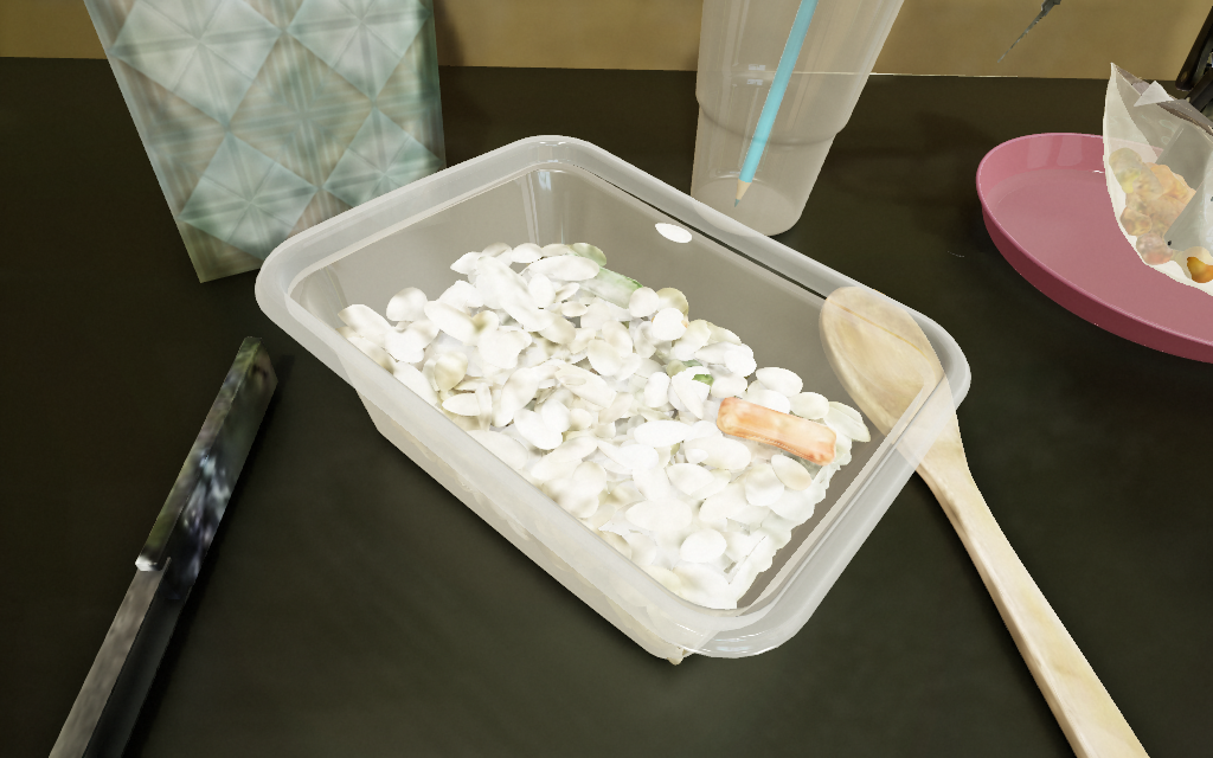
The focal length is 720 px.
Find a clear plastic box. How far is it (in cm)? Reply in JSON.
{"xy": [436, 237], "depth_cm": 25.5}
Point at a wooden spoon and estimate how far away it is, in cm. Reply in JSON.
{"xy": [1063, 657], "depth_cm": 21.3}
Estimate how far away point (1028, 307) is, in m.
0.341
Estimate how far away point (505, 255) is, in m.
0.270
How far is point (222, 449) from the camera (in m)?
0.223
